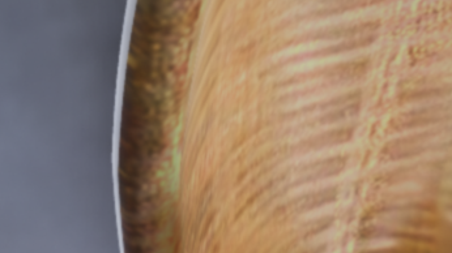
### how far do the fingers have to go forward to get to pixel (30, 9)
Answer in inches.
1.4 inches

### For alignment with pixel (30, 9), would you move the gripper left or right?
left

